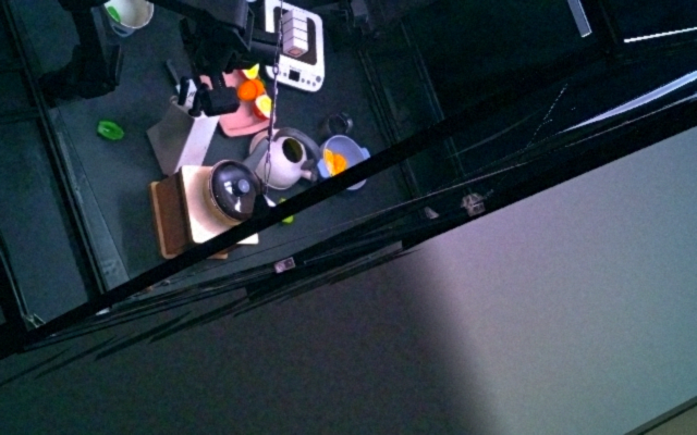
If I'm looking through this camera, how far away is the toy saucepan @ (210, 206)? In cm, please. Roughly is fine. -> 262
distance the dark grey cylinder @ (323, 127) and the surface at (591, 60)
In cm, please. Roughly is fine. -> 150
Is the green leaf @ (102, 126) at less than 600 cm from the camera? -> Yes.
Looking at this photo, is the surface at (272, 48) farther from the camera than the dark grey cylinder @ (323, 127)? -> No.
